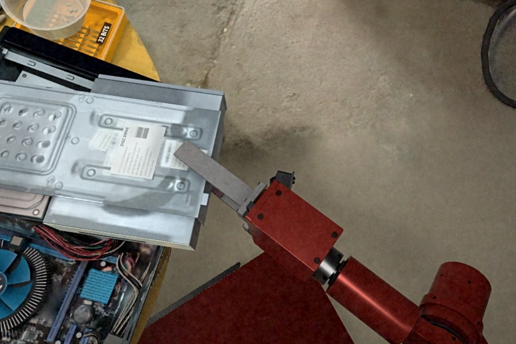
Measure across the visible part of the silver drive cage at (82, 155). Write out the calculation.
Actual size ≈ 16.4 cm
Endpoints: (71, 232), (93, 82)
Size in pixels = √((93 - 71)² + (232 - 82)²) = 152 px
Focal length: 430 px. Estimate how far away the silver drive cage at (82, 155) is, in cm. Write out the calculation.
Depth = focal length × actual size / size in pixels = 430 × 16.4 / 152 = 46.4 cm
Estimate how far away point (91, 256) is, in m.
0.530
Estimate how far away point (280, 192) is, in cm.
37.2
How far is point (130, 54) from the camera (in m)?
0.671
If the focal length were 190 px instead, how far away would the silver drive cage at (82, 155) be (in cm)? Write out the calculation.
Depth = focal length × actual size / size in pixels = 190 × 16.4 / 152 = 20.5 cm
